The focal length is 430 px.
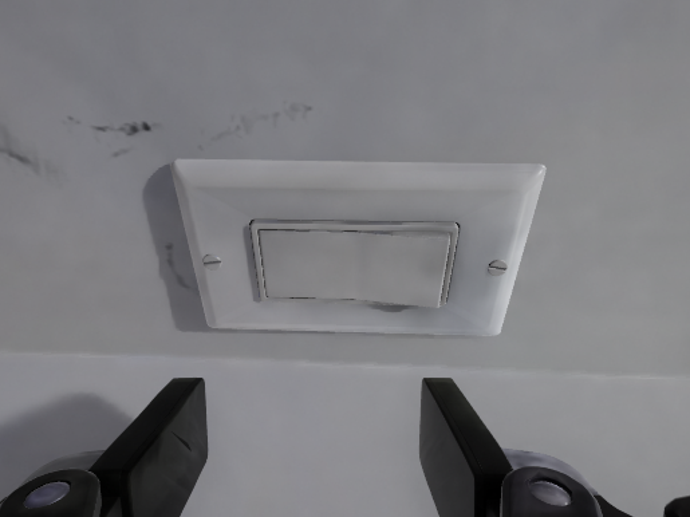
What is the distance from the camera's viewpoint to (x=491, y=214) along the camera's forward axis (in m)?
0.138

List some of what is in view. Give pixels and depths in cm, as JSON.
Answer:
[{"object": "light switch rocker", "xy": [401, 273], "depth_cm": 14.7}]

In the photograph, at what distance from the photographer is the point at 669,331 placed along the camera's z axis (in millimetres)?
169

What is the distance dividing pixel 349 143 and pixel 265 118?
0.026 metres

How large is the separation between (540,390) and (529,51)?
12.7cm

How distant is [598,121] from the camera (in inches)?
4.97

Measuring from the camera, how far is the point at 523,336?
17.3 centimetres

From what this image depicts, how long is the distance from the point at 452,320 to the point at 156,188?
4.53 inches

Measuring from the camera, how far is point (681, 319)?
165 mm

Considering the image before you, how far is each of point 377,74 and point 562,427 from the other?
0.141m

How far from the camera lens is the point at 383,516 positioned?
0.135m

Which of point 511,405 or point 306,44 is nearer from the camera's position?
point 306,44

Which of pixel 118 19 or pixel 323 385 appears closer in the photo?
pixel 118 19

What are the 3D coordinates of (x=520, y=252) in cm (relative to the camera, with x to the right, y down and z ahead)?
(5.9, -0.2, 14.8)

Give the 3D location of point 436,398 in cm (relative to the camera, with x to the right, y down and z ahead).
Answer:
(1.9, 2.9, 8.9)

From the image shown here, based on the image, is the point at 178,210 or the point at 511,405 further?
the point at 511,405

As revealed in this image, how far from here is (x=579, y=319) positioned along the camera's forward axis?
6.58 inches

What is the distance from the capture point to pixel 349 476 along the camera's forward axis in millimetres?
145
